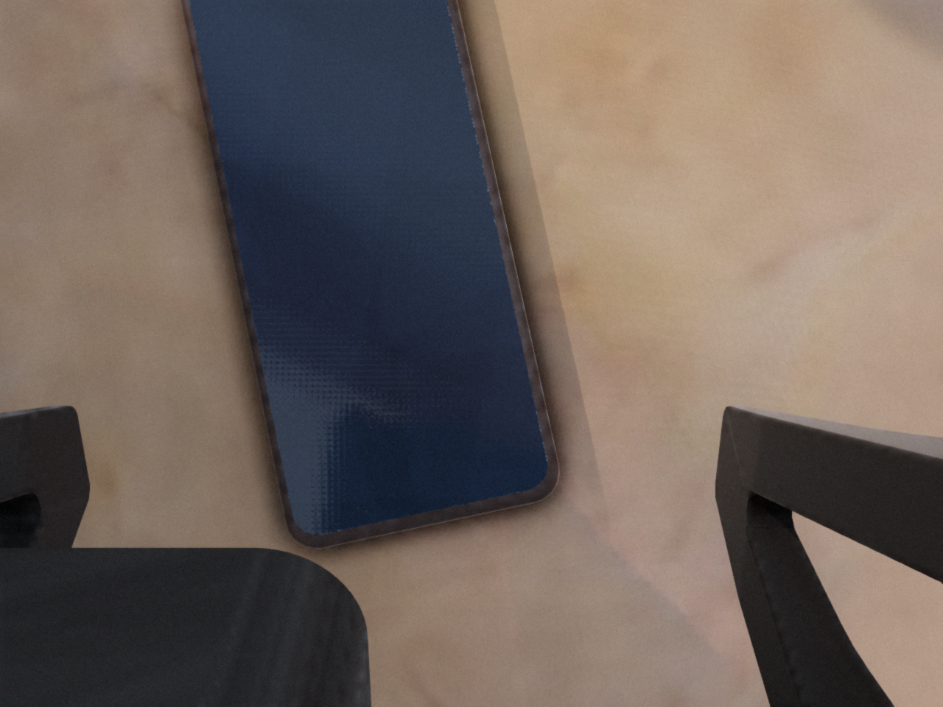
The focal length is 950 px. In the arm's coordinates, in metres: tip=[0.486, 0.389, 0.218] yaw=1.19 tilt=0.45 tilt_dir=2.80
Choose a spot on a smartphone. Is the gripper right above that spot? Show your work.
Smartphone: at (363, 148)
Where the gripper would land: (445, 429)
Offset right in the image ≈ -0.023 m
Offset up in the image ≈ 0.079 m
Image right, in the arm's axes = (cos(yaw), sin(yaw)) = (cos(1.19), sin(1.19)) = (0.372, 0.928)
Image up, in the arm's axes = (-sin(yaw), cos(yaw)) = (-0.928, 0.372)
Move = offset right × image right + offset up × image up = -0.023 × (0.372, 0.928) + 0.079 × (-0.928, 0.372) = (-0.082, 0.008) m
Target = tip + move = (0.486, 0.389) + (-0.082, 0.008) = (0.404, 0.397) m
Length of the move = √((-0.082)² + 0.008²) = 0.082 m
Lined up (within 0.02 m)? 0.082 ≥ 0.02, so no
